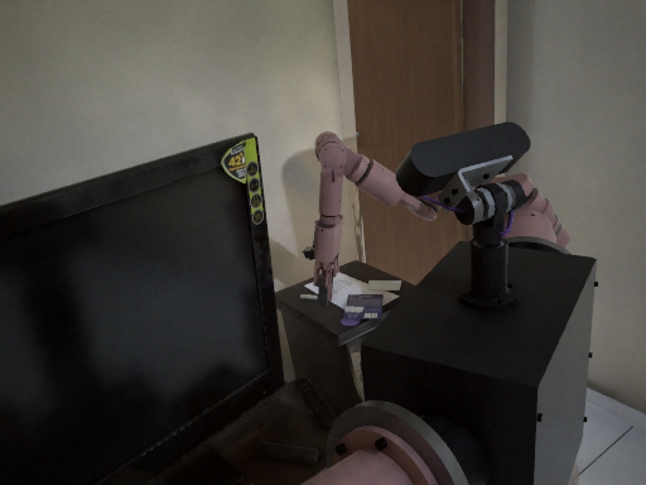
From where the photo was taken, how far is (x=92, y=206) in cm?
99.7

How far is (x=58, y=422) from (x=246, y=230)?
1.681ft

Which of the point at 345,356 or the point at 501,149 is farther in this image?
the point at 345,356

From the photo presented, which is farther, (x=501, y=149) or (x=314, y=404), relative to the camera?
(x=314, y=404)

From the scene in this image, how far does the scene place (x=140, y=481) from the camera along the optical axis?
1213 mm

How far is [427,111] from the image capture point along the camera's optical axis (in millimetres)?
2468

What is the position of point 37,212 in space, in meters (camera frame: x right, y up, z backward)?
(-0.446, 0.046, -0.930)

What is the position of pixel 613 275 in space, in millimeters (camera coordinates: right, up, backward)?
(1050, -121, -2154)

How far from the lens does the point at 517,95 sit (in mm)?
2245

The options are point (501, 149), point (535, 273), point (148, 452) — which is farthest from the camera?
point (148, 452)

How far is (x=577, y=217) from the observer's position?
220.1 cm

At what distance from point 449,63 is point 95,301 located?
173.7 centimetres

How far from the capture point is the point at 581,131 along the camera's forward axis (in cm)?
208.6

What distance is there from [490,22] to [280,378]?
4.943ft

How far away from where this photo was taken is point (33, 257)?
95.2 centimetres

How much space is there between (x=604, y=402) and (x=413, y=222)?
1.07 m

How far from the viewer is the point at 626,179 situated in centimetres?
200.8
